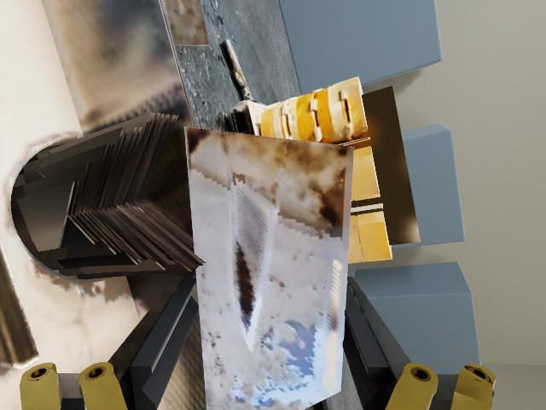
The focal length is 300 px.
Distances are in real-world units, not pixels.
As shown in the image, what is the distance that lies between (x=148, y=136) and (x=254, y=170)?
0.059m

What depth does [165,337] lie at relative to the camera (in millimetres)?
123

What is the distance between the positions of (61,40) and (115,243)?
0.138 meters

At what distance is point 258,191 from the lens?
14.4 cm

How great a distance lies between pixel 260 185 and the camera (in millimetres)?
143

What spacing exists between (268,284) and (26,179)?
140mm

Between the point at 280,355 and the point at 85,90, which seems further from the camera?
the point at 85,90

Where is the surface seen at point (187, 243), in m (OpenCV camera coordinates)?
(-0.048, 0.022, 0.170)

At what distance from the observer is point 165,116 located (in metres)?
0.157

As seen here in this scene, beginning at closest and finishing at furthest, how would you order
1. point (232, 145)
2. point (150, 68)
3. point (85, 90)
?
point (232, 145) → point (150, 68) → point (85, 90)

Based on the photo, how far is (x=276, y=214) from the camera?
143mm

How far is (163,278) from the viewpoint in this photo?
196mm

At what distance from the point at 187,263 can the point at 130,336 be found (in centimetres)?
4.4

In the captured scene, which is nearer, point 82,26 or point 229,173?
point 229,173

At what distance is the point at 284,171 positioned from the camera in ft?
0.449

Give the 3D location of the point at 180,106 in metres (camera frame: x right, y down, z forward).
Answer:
(-0.050, -0.053, 0.164)

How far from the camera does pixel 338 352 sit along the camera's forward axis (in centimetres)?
14.9

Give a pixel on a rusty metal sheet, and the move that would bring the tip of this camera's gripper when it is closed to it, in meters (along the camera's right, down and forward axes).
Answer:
(295, 261), offset (0.016, -0.021, -0.041)
